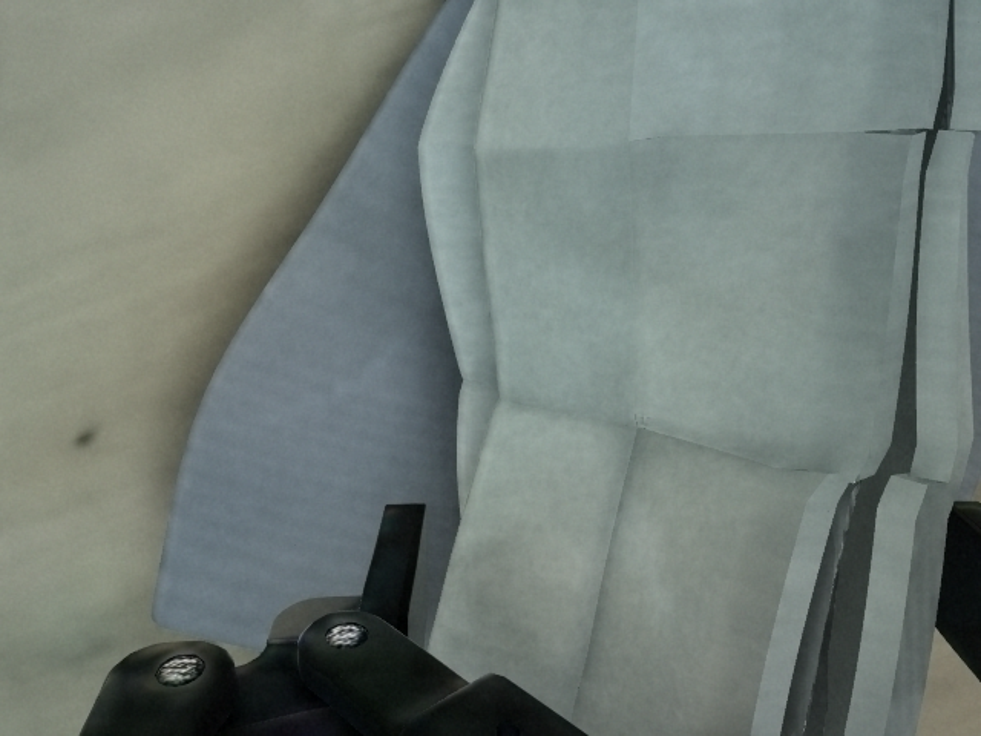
Operator: What move in the gripper's own frame would carry the fingertips to the spot at pixel x=446, y=259? Give it in inches. Round it. Reply in plain English.
Robot: 2 inches to the left, 2 inches up and 1 inch forward.
Operator: What move in the gripper's own frame would carry the fingertips to the spot at pixel x=158, y=167? Give it in inches. Round it. Reply in plain English.
Robot: 4 inches to the left, 2 inches up and 2 inches forward.
Operator: What move in the gripper's own frame would carry the fingertips to the spot at pixel x=227, y=23? Give it in inches. Round it. Reply in plain English.
Robot: 4 inches to the left, 4 inches up and 2 inches forward.
